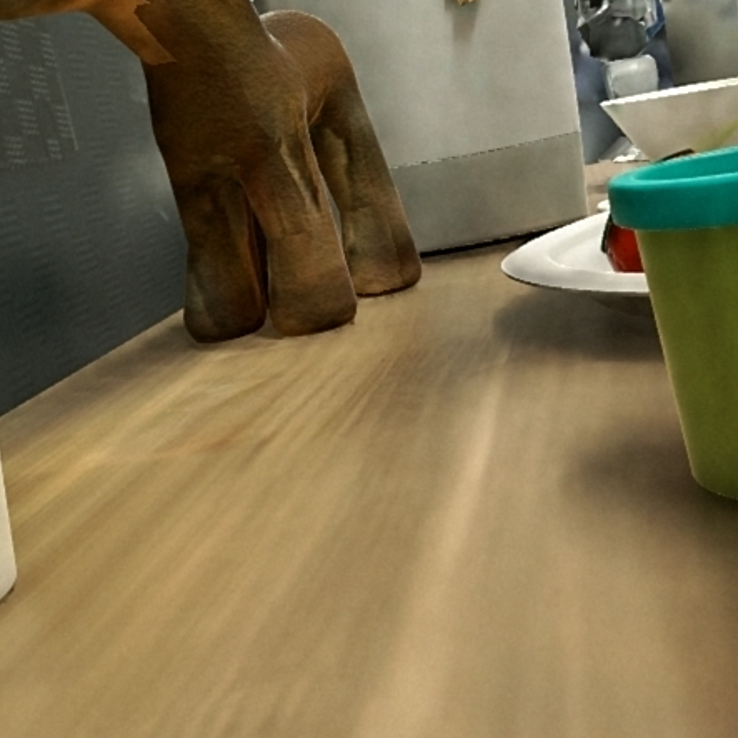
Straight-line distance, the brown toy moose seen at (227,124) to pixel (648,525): 25.1 centimetres.
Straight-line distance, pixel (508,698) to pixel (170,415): 20.2 centimetres.
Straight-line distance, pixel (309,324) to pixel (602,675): 27.2 centimetres.
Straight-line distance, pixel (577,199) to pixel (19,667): 39.7 centimetres.
